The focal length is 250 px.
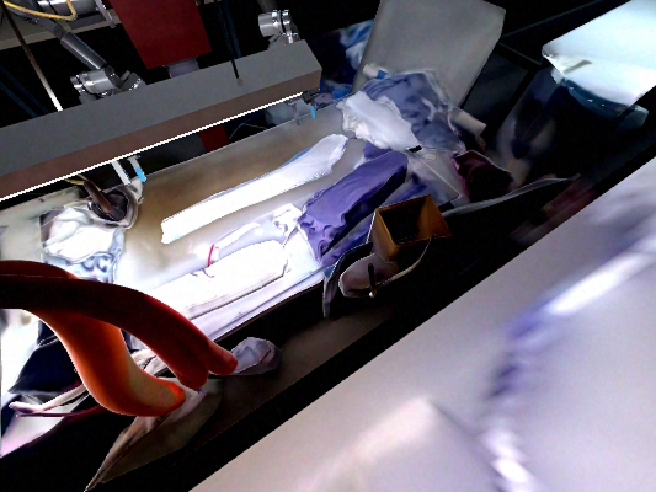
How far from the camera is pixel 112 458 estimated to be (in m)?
0.584

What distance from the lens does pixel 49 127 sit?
262mm

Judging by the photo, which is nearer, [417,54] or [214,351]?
[214,351]

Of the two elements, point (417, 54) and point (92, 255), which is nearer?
point (92, 255)

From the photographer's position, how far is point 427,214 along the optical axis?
0.728m

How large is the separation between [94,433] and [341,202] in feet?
2.969

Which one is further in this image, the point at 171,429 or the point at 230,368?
the point at 171,429

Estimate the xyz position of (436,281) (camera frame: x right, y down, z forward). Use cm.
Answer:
(54.6, 17.8, 126.6)

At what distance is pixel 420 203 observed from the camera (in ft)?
2.376

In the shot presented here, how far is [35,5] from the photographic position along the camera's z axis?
74.8 cm

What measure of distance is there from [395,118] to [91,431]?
1.475m

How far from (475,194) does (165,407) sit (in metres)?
1.273

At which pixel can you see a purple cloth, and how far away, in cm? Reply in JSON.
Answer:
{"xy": [332, 218], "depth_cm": 87.0}

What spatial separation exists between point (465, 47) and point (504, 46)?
35.47 inches

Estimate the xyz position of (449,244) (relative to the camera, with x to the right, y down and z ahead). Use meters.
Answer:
(0.423, -0.005, 0.874)

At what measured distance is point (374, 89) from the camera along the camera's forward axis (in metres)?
1.207

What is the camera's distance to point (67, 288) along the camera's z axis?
20.7 centimetres

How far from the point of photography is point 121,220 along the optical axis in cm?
92.0
